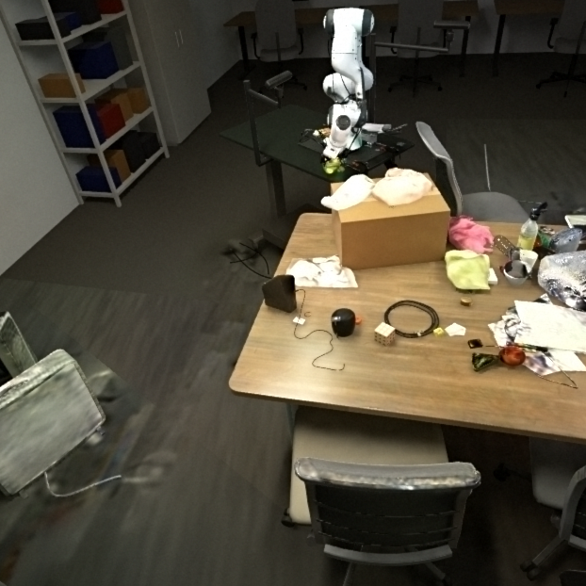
### Is the pale pink cloth at column 411, row 184 more in the foreground than the spot at column 208, row 391?
1) Yes
2) No
1

### Say which is nearer to the lens: the brown cardboard box at column 402, row 236 or the white sheets at column 577, row 328.
1) the white sheets
2) the brown cardboard box
1

### Straight-line distance, the white sheets at column 577, row 328 to the white cloth at column 333, row 277?
1) 1.47 m
2) 0.96 m
2

### Estimate how far from the lens the white cloth at column 333, row 277 is.
1) 4.04 m
2) 2.14 m
2

### If you measured straight from the spot at column 242, row 295 to the pale pink cloth at column 411, row 184 with a ruler, what would you get?
1) 0.78 m
2) 0.41 m
3) 1.51 m
3

### What is the distance between the camera and the spot at column 242, row 295?
1) 1.70 m
2) 6.26 m
3) 3.26 m
3

### The white papers at column 560, row 357 and the spot at column 109, row 301: which is further from the camera?
1) the white papers at column 560, row 357
2) the spot at column 109, row 301
2

